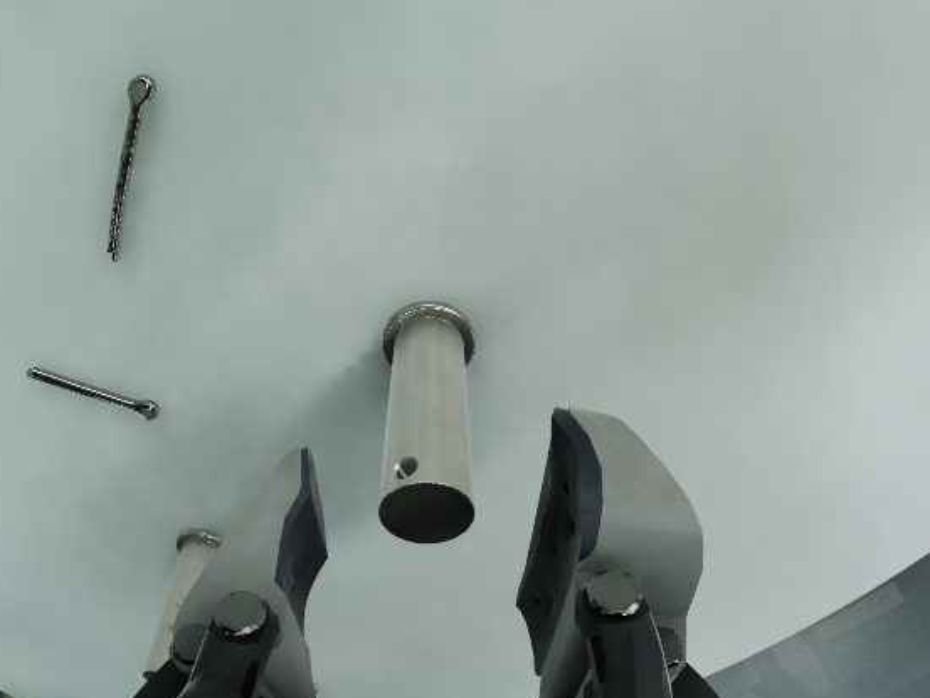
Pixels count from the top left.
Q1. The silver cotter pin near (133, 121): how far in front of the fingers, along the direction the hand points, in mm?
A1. It's 44 mm.

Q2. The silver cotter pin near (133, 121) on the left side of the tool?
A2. yes

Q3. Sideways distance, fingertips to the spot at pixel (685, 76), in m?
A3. 0.064 m right.

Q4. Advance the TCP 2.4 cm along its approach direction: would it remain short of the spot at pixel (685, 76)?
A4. yes

